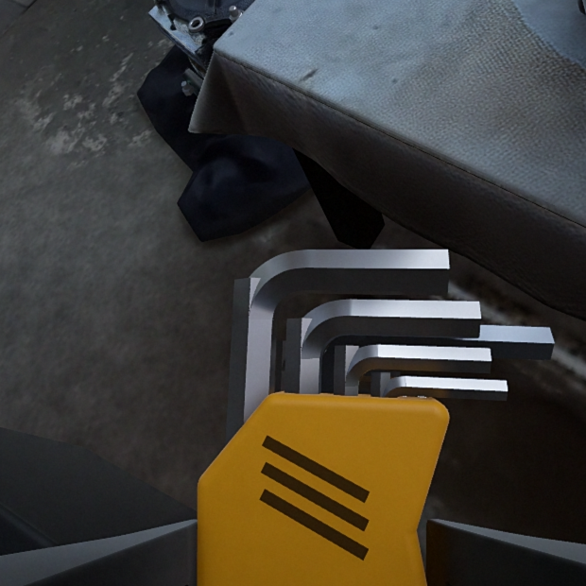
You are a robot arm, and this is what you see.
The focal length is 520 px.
<question>Distance, the point at column 399, row 384 to the point at column 325, row 328 in centimeters? Format: JSON</question>
<answer>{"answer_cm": 1.8}</answer>
<question>Distance, the point at column 114, row 555 to the point at column 334, row 266 in centimeters? Format: JSON</question>
<answer>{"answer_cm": 6.5}</answer>
<question>Distance, the point at column 93, row 527 to the point at column 275, row 181 in centimeters? Format: JSON</question>
<answer>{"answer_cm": 36.4}</answer>
<question>camera to the point at column 325, row 328 distance pls
Answer in centimeters. Format: JSON</question>
<answer>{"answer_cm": 10.6}</answer>
